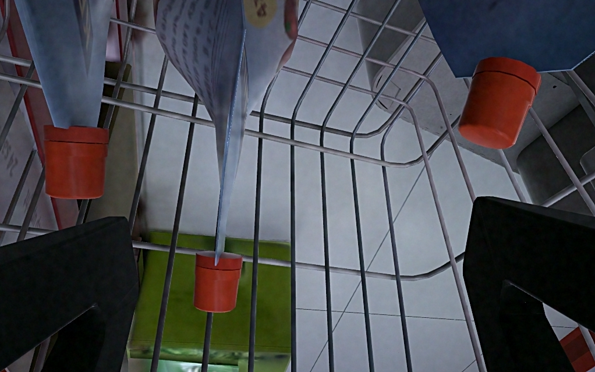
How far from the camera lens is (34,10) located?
0.376 feet

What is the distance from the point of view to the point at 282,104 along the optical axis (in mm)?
1003

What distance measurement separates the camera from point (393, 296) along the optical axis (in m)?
1.586

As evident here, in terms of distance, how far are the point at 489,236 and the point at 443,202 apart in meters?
1.223

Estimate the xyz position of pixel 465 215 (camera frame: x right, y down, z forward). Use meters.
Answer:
(0.420, 0.074, 1.291)

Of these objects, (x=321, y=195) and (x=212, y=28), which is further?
(x=321, y=195)

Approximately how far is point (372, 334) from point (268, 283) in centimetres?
68.5

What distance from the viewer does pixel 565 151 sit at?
0.704 meters

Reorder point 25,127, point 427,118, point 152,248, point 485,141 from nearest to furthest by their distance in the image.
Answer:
point 485,141 < point 152,248 < point 25,127 < point 427,118

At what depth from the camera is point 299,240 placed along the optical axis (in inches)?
53.01

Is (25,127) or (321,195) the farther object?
(321,195)

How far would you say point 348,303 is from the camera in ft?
5.278

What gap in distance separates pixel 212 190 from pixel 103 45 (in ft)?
3.283

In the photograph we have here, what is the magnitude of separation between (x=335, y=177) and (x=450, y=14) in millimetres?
993

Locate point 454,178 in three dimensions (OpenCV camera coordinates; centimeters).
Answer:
(36.0, -1.7, 118.4)

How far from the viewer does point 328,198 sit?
1.222 meters

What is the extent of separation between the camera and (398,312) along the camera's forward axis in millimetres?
1667

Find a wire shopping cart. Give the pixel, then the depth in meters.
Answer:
(287,120), 0.361 meters
